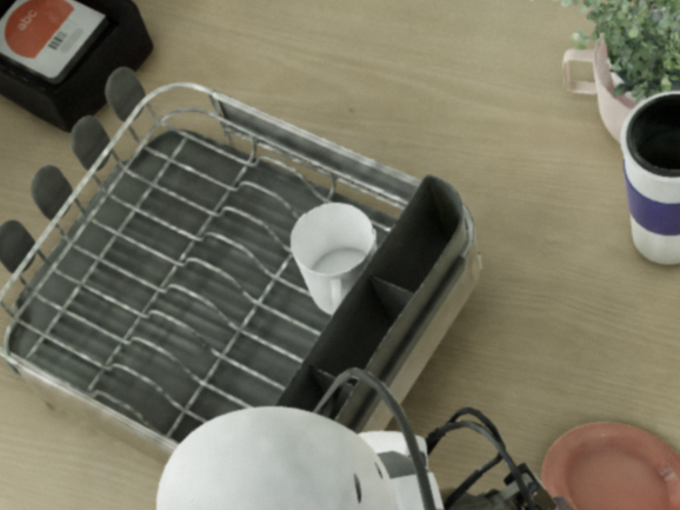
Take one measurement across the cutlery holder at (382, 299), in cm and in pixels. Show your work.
Actual span: about 7.3 cm
Edge pixels: (351, 287), (423, 334)
Span in pixels = sqrt((423 - 351)^2 + (334 - 287)^2) = 86 px
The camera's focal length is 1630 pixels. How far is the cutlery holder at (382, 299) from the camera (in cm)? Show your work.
Distance = focal length * actual span / span in pixels = 1630 * 7.3 / 86 = 138.4 cm
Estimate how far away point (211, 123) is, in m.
1.637
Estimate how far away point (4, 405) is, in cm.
154.6
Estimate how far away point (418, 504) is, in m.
1.083
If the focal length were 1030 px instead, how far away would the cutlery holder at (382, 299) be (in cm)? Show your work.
Distance = focal length * actual span / span in pixels = 1030 * 7.3 / 86 = 87.4 cm
